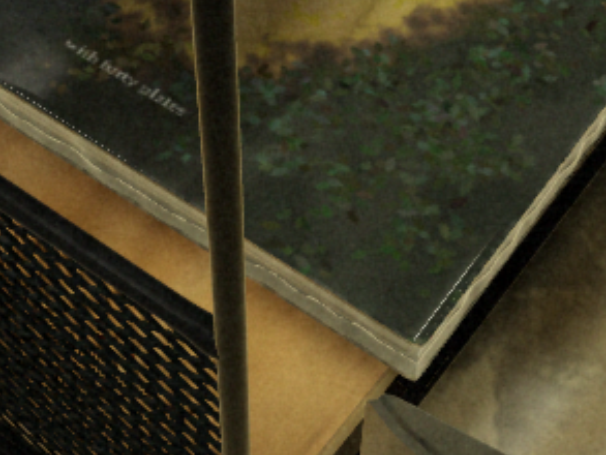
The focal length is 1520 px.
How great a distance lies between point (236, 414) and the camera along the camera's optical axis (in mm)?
182

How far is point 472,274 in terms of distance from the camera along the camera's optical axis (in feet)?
0.848

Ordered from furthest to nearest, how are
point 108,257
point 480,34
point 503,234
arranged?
point 480,34, point 503,234, point 108,257

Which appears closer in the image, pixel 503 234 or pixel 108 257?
pixel 108 257

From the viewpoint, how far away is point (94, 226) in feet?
0.910

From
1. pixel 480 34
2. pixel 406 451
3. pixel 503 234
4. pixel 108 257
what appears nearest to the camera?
pixel 406 451

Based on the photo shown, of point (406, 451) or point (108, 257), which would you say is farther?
point (108, 257)

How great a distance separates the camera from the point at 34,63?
0.915ft

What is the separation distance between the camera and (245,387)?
17.8 cm

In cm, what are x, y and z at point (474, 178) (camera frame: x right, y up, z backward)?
(3.0, 0.9, -26.9)

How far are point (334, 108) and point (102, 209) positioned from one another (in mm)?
47

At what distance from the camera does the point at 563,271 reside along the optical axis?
0.293 metres

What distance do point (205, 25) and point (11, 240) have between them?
0.081 meters

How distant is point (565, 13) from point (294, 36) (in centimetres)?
5.1

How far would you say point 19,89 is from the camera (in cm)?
27.6

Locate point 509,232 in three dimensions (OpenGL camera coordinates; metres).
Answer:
(0.035, -0.001, -0.264)

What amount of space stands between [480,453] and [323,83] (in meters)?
0.179

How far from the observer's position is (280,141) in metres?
0.271

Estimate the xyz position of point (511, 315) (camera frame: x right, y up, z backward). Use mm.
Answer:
(39, -16, -287)

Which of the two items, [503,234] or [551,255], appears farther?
[551,255]

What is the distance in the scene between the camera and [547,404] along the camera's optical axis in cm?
27.7

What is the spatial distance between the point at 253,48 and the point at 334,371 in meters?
0.063

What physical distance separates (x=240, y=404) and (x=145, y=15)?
0.124 meters
